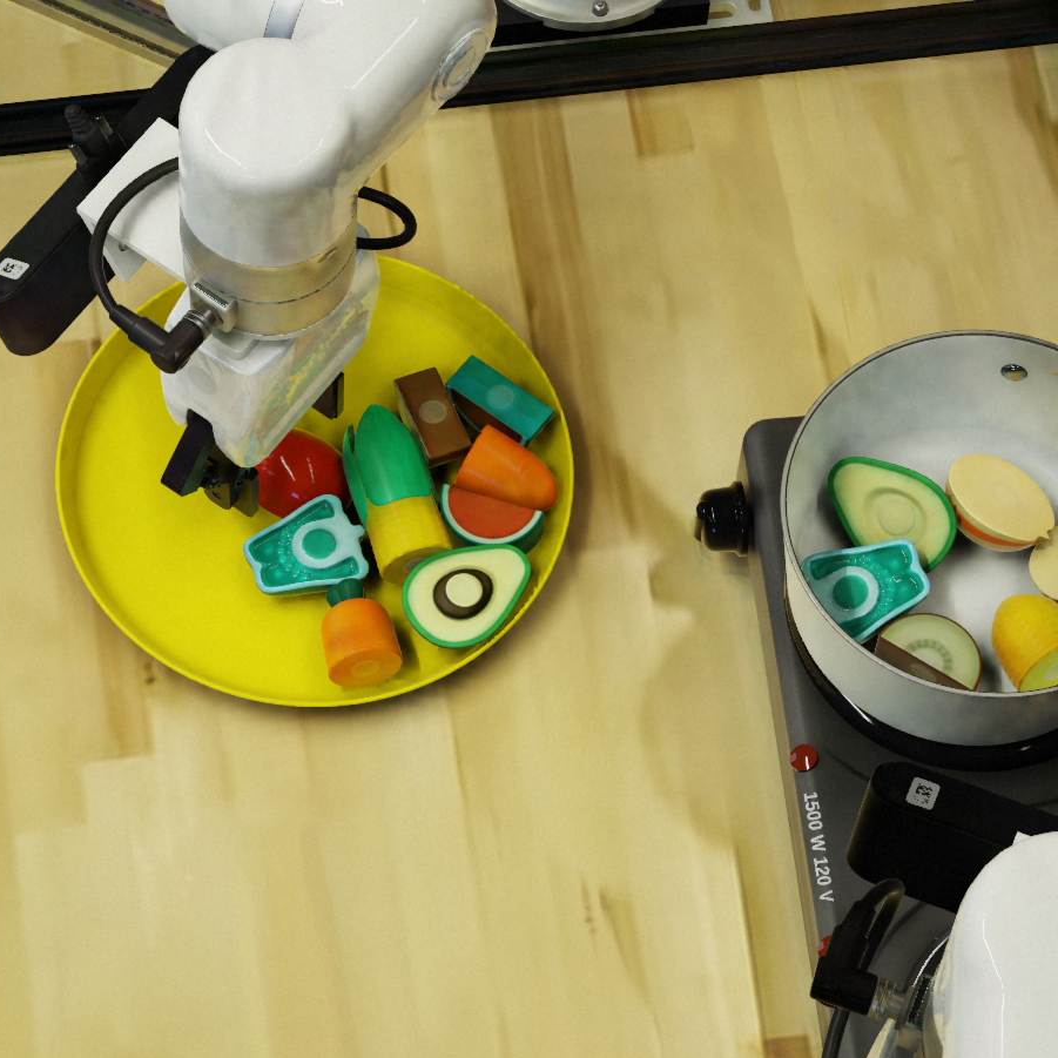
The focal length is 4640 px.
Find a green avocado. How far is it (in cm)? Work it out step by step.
Location: (462, 591)
Endpoints: (404, 609), (525, 585)
Size in the image = sqrt((525 - 404)^2 + (609 - 585)^2) = 123 px
Real size: about 6.0 cm
Depth = focal length * real size / size in the image = 4640 * 6.0 / 123 = 226.3 cm
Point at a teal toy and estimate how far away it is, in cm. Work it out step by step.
Location: (311, 551)
Endpoints: (255, 575), (363, 528)
Size in the image = sqrt((363 - 255)^2 + (575 - 528)^2) = 118 px
Real size: about 5.7 cm
Depth = focal length * real size / size in the image = 4640 * 5.7 / 118 = 224.1 cm
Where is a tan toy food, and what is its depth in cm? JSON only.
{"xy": [992, 520], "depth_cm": 212.2}
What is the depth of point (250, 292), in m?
2.03
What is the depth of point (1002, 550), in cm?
213.2
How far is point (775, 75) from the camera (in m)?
2.36
